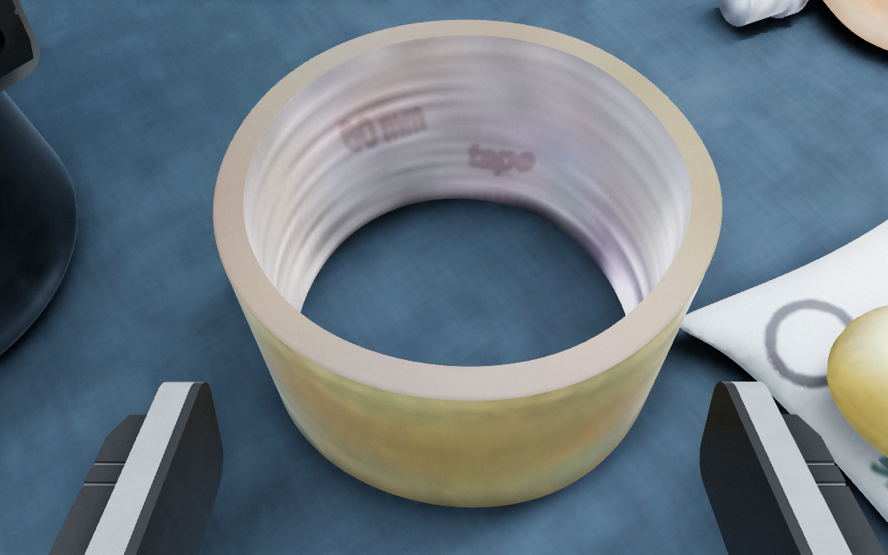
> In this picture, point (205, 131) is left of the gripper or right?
left
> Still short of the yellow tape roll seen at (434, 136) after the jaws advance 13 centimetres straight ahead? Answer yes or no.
no
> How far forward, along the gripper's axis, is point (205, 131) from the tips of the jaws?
approx. 10.4 centimetres
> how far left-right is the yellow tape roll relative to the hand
left by 0.5 centimetres
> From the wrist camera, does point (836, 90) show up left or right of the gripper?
right
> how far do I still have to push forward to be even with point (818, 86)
approx. 11.9 centimetres
